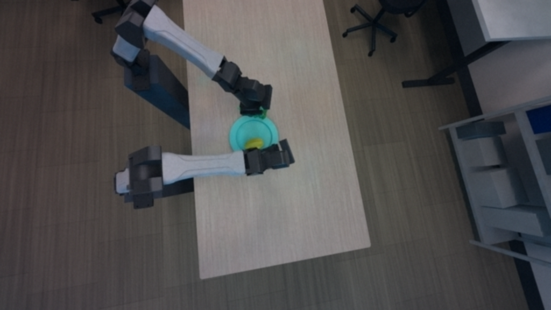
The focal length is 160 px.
What's the z-distance of point (282, 203) from the camera? Round it.
Answer:
Maybe 80 centimeters.
depth of point (365, 148)
Round it.
Answer:
Somewhere near 168 centimeters.
Tell me which of point (291, 16) and point (89, 177) is more distant from the lens.
Answer:
Farther: point (89, 177)
I'm wondering how far point (291, 16) is from point (311, 279). Round it.
Answer:
Around 202 centimeters.
Which has the larger depth value, point (311, 279) or point (362, 233)?
Answer:
It would be point (311, 279).
Along the viewing direction, how far away is point (315, 6)? Round it.
Answer:
Its depth is about 98 centimeters.
